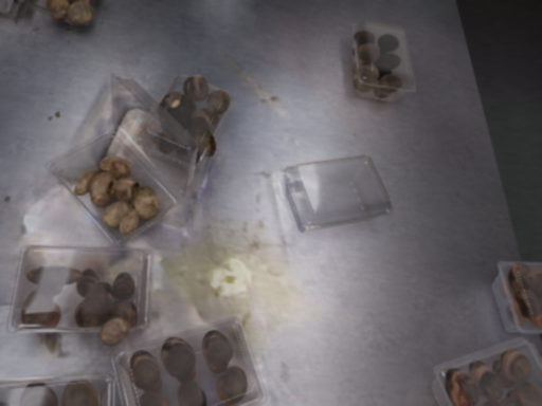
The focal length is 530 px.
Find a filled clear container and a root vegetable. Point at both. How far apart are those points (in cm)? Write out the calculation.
Filled clear container: pixel (65, 302), depth ≈ 61.6 cm
Root vegetable: pixel (85, 187), depth ≈ 75.6 cm
Offset in the image plane ≈ 14.1 cm
Depth offset = 75.6 − 61.6 = 14.0 cm
Distance = √(offset in the image plane² + depth offset²) = √(14.1² + 14.0²) = 19.9 cm
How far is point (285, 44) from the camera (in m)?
1.049
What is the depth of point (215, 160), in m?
0.867
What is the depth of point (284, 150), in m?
0.910
